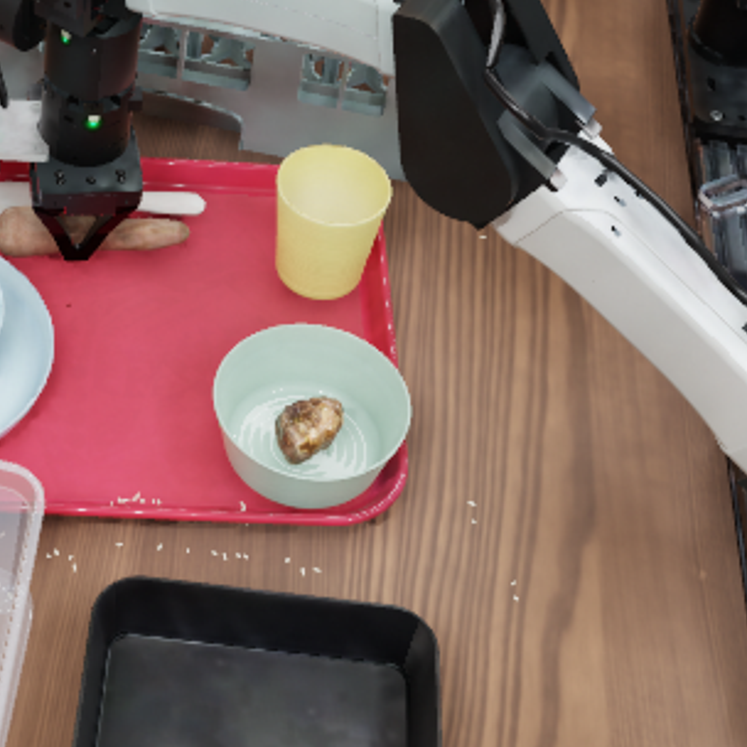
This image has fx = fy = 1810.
approx. length of the yellow cup: 0.10 metres
depth to the yellow cup: 1.18 metres
the yellow cup grasp width: 0.07 metres
